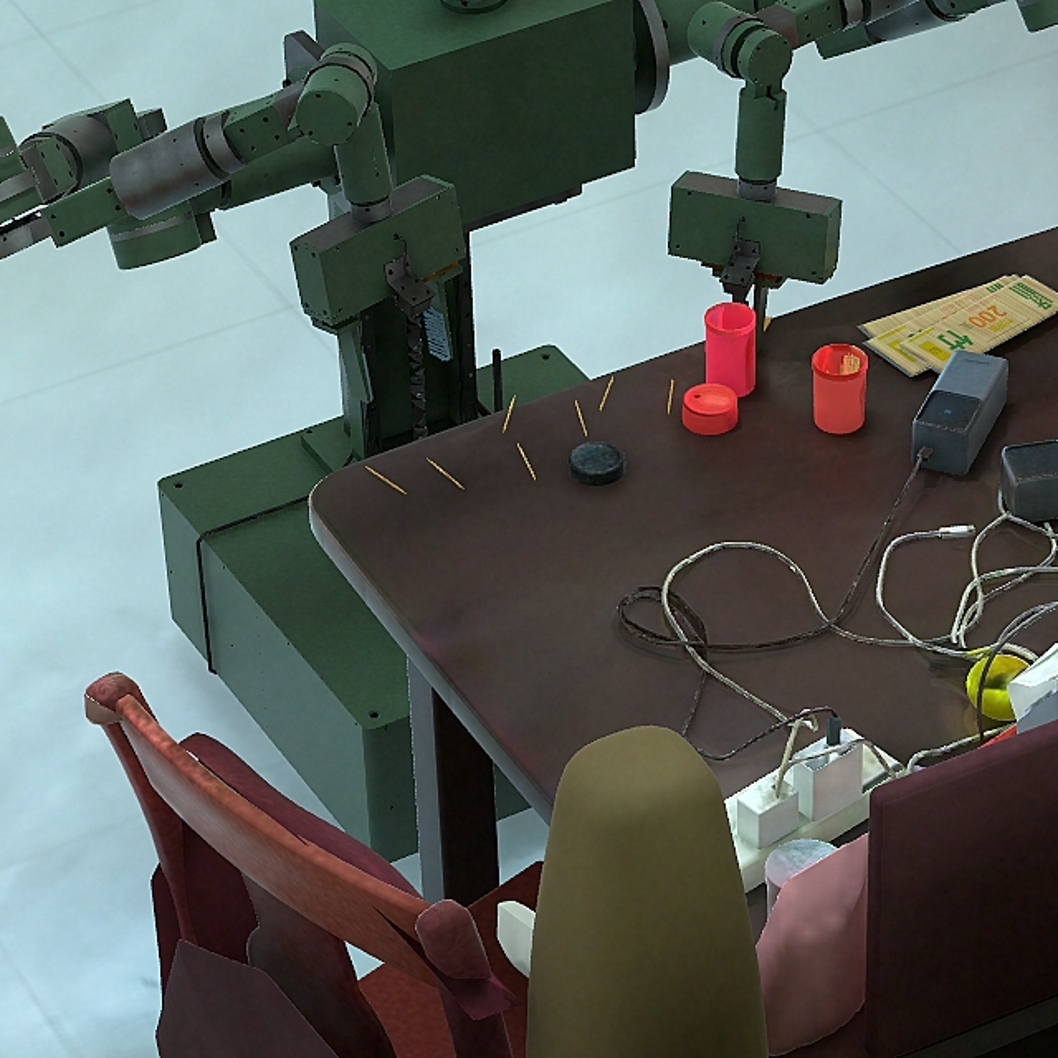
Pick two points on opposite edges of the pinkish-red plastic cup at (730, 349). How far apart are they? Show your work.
Actual size ≈ 4.6 cm
Edge pixels: (706, 349), (755, 349)
Apparent size = 755 − 706 = 49 px
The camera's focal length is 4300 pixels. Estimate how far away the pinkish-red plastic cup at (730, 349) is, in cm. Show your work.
Depth = focal length × actual size ÷ apparent size = 4300 × 4.6 ÷ 49 = 403.7 cm
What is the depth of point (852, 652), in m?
3.698
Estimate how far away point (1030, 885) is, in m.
3.259
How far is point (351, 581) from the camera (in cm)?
383.8
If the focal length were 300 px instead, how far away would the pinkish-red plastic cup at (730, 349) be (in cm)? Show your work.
Depth = focal length × actual size ÷ apparent size = 300 × 4.6 ÷ 49 = 28.2 cm
